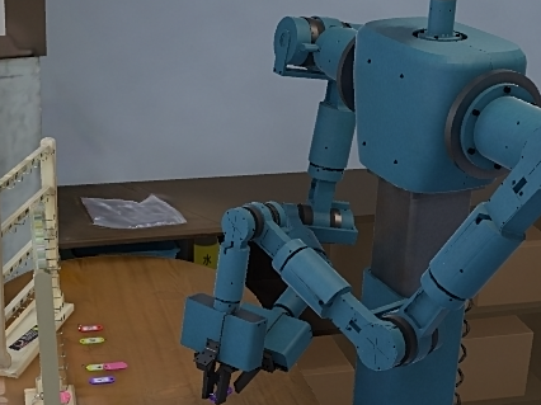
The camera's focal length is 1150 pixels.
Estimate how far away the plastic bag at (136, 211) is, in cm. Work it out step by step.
Actual size ≈ 21.7 cm
Endpoints: (89, 213), (179, 211)
Apparent size = √((179 - 89)² + (213 - 211)²) = 90 px
Distance = focal length · actual size / apparent size = 1150 · 21.7 / 90 = 277.3 cm
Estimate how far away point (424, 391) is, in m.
2.086
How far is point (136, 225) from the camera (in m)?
2.715
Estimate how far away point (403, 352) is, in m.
1.723
